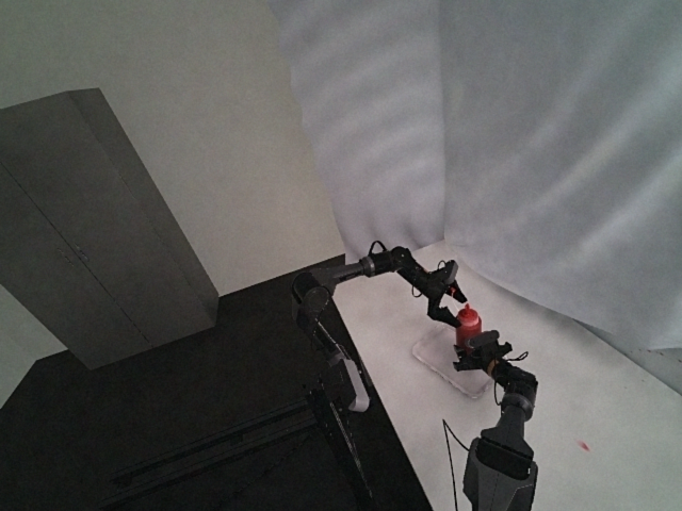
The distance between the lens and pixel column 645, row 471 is 0.71 metres.
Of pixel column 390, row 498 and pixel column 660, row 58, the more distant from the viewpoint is pixel column 390, row 498.
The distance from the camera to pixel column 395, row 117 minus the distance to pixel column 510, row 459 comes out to 0.95 metres.
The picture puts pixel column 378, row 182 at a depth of 1.70 metres.
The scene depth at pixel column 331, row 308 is 2.51 metres.
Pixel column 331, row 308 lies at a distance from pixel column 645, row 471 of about 1.95 metres.
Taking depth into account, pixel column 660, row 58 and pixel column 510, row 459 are 0.73 metres apart.
